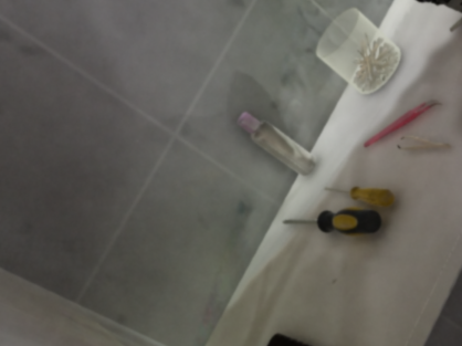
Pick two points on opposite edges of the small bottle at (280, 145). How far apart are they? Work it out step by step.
Physical span ≈ 9.1 cm
Opposite edges: (256, 128), (312, 168)
Span in pixels = √((312 - 256)² + (168 - 128)²) = 69 px
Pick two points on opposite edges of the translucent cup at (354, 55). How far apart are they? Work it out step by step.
Physical span ≈ 7.2 cm
Opposite edges: (338, 73), (379, 29)
Span in pixels = √((379 - 338)² + (73 - 29)²) = 60 px
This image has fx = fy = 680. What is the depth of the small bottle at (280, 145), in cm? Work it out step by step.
Distance = focal length · physical span / span in pixels = 680 · 9.1 / 69 = 89.7 cm
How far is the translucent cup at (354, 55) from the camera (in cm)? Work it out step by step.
Distance = focal length · physical span / span in pixels = 680 · 7.2 / 60 = 81.6 cm
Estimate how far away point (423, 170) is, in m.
0.700
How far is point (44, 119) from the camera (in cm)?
73.5
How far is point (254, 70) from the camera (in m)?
0.862
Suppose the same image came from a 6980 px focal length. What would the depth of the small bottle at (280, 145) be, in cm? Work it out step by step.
Distance = focal length · physical span / span in pixels = 6980 · 9.1 / 69 = 920.6 cm
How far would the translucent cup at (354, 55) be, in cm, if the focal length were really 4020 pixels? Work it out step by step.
Distance = focal length · physical span / span in pixels = 4020 · 7.2 / 60 = 482.4 cm
